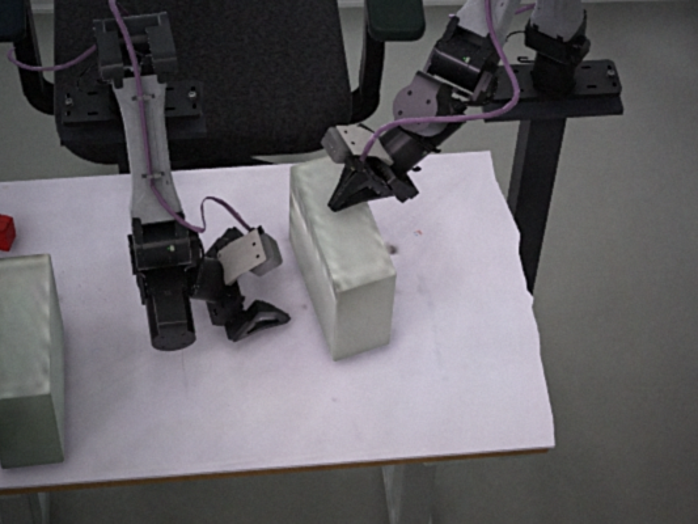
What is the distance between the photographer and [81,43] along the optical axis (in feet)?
9.109

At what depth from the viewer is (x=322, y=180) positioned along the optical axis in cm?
220.9

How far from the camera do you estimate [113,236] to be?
233.5 centimetres

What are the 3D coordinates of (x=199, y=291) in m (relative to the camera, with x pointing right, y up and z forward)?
(-0.191, -0.038, 2.175)

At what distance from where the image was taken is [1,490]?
2099 mm

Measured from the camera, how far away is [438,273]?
7.592 feet

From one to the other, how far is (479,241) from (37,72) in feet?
2.707

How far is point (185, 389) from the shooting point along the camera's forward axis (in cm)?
218.0

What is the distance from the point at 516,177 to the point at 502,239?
0.350 metres

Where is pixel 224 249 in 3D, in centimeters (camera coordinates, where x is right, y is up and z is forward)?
(-16.1, 1.6, 220.1)

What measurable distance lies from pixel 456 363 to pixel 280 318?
23.8 centimetres

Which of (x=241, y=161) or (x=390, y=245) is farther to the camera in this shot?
(x=241, y=161)

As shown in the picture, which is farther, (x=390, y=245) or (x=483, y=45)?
(x=390, y=245)

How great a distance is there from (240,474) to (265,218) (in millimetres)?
403

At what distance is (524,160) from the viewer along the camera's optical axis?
2.621 m

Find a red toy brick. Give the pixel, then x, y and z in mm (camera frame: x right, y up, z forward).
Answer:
(3, 231), at (-463, 41, 2282)

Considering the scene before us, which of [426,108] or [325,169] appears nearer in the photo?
[426,108]

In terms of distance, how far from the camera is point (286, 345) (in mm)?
2230

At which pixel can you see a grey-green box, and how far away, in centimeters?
(17, 336), 203.4 centimeters
